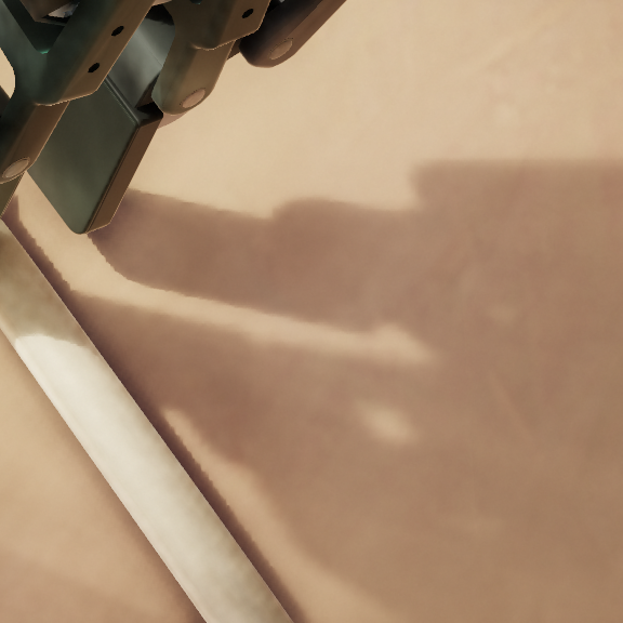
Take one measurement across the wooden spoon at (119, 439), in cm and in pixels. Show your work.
True span: about 1.2 cm
Endpoints: (92, 459), (147, 420)
Span in pixels = sqrt((147 - 92)^2 + (459 - 420)^2) = 67 px
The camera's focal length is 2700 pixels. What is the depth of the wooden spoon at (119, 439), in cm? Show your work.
Distance from the camera = focal length * true span / span in pixels = 2700 * 1.2 / 67 = 48.4 cm
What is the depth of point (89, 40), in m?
0.433
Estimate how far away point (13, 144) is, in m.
0.455
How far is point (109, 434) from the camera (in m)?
0.494
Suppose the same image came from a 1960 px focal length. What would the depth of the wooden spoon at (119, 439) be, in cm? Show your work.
Distance from the camera = focal length * true span / span in pixels = 1960 * 1.2 / 67 = 35.1 cm
